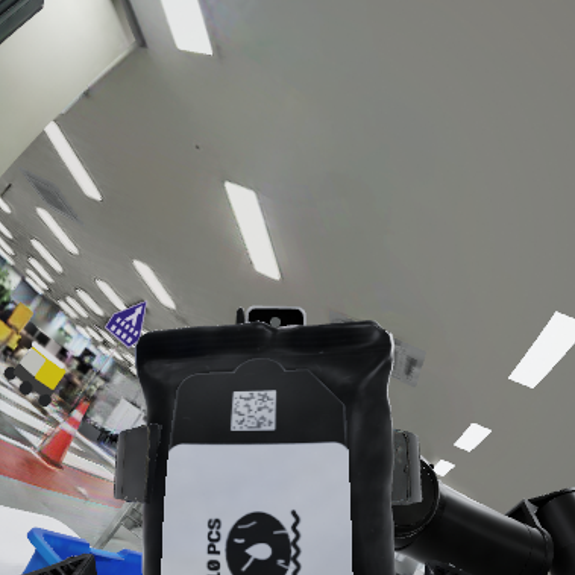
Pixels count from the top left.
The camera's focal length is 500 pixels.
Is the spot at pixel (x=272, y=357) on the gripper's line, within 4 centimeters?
Nope

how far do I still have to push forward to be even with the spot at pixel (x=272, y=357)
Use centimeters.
About 1.2 centimeters.

